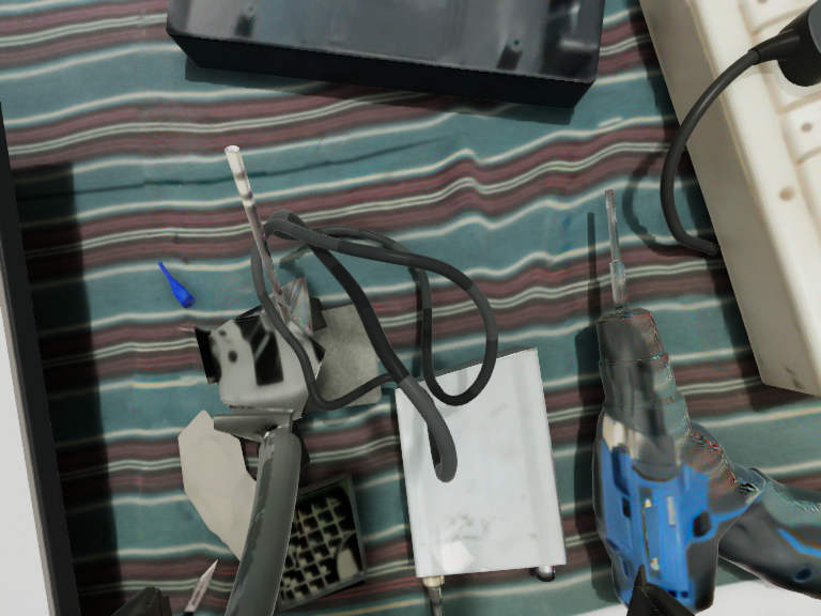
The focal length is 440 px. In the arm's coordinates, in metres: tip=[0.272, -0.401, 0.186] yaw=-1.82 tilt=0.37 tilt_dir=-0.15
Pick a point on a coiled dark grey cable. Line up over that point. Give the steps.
Coiled dark grey cable: pixel (440, 436)
Going straight down, the gripper lands at: (419, 429)
Error right in the picture ≈ 0.009 m
Error up in the picture ≈ 0.023 m
Picture right, in the arm's axes = (cos(yaw), sin(yaw)) = (cos(-1.82), sin(-1.82)) = (-0.247, -0.969)
Picture up, in the arm's axes = (-sin(yaw), cos(yaw)) = (0.969, -0.247)
Move = error right × picture right + error up × picture up = 0.009 × (-0.247, -0.969) + 0.023 × (0.969, -0.247) = (0.020, -0.014) m
New position = tip + move = (0.272, -0.401) + (0.020, -0.014) = (0.292, -0.415) m
Length of the move = √(0.020² + (-0.014)²) = 0.024 m
Lined up to begin with (within 0.02 m)? 0.024 ≥ 0.02, so no
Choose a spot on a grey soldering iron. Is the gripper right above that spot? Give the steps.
Grey soldering iron: pixel (270, 504)
Going straight down, the gripper lands at: (419, 429)
Error right in the picture ≈ -0.056 m
Error up in the picture ≈ -0.014 m
Picture right, in the arm's axes = (cos(yaw), sin(yaw)) = (cos(-1.82), sin(-1.82)) = (-0.247, -0.969)
Picture up, in the arm's axes = (-sin(yaw), cos(yaw)) = (0.969, -0.247)
Move = error right × picture right + error up × picture up = -0.056 × (-0.247, -0.969) + (-0.014) × (0.969, -0.247) = (0.000, 0.058) m
New position = tip + move = (0.272, -0.401) + (0.000, 0.058) = (0.272, -0.343) m
Length of the move = √(0.000² + 0.058²) = 0.058 m
Lined up (within 0.02 m)? 0.058 ≥ 0.02, so no
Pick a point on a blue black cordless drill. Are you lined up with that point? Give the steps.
Blue black cordless drill: pixel (647, 444)
Going straight down, the gripper lands at: (419, 429)
Error right in the picture ≈ 0.113 m
Error up in the picture ≈ -0.002 m
Picture right, in the arm's axes = (cos(yaw), sin(yaw)) = (cos(-1.82), sin(-1.82)) = (-0.247, -0.969)
Picture up, in the arm's axes = (-sin(yaw), cos(yaw)) = (0.969, -0.247)
Move = error right × picture right + error up × picture up = 0.113 × (-0.247, -0.969) + (-0.002) × (0.969, -0.247) = (-0.030, -0.109) m
New position = tip + move = (0.272, -0.401) + (-0.030, -0.109) = (0.242, -0.510) m
Length of the move = √((-0.030)² + (-0.109)²) = 0.113 m
Lined up (within 0.02 m)? 0.113 ≥ 0.02, so no
